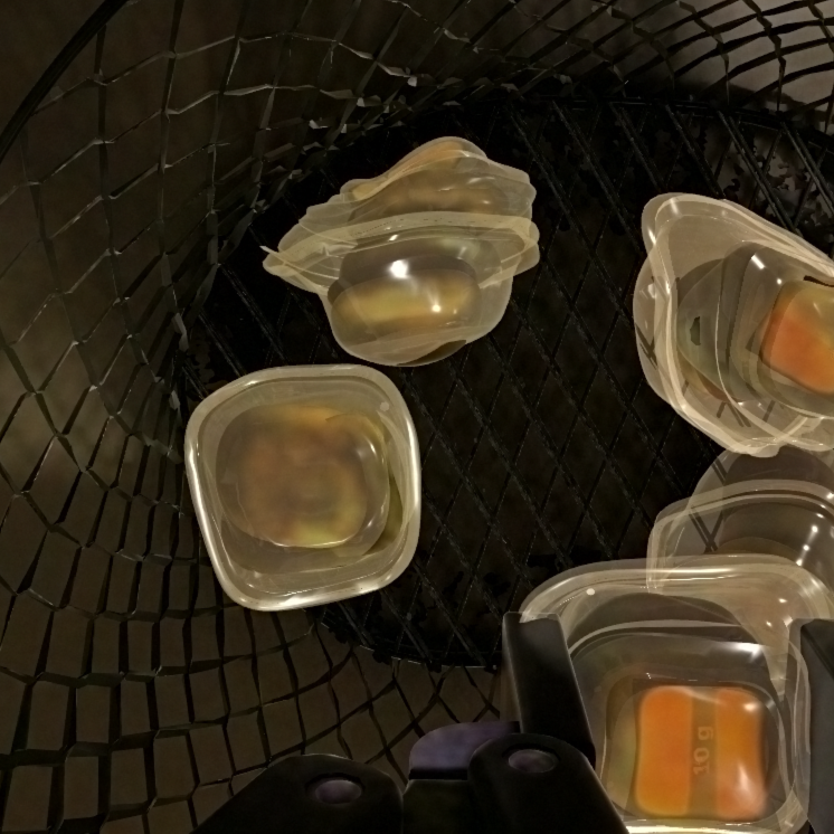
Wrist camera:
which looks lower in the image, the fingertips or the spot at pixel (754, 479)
The fingertips
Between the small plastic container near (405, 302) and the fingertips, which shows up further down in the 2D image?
The fingertips
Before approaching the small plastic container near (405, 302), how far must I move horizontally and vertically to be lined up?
Left by 36 mm / up by 44 mm
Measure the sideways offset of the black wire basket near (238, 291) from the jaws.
Left by 68 mm
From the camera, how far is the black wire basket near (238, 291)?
240 mm
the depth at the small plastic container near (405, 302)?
201 mm
